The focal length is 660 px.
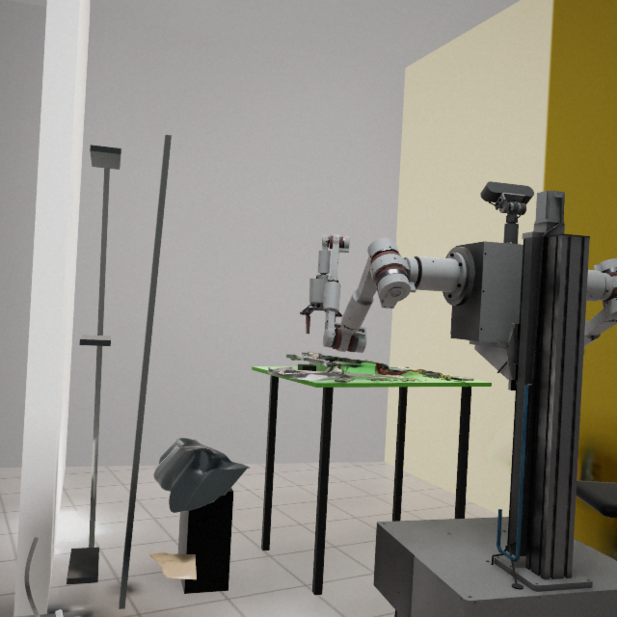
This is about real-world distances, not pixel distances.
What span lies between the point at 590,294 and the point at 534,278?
354 millimetres

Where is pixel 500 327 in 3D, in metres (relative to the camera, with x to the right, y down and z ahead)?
(0.527, 0.052, 1.822)

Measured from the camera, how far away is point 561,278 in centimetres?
163.5

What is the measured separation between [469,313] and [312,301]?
58.0 centimetres

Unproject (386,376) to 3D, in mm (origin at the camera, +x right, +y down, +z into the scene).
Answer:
(314, 275, 2688)

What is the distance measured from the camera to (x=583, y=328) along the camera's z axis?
1.654 metres

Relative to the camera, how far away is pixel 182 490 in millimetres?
2362

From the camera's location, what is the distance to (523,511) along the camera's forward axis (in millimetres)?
1707

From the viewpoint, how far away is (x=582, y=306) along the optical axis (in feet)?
5.422

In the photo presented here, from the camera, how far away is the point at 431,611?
168.2 cm

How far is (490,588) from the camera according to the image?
1600 millimetres

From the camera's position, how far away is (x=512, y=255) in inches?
72.01

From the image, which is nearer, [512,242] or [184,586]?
[512,242]

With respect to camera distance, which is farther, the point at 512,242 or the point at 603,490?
the point at 603,490

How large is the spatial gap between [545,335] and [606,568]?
0.662 m

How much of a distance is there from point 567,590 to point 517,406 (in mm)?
453

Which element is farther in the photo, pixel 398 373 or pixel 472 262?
pixel 398 373
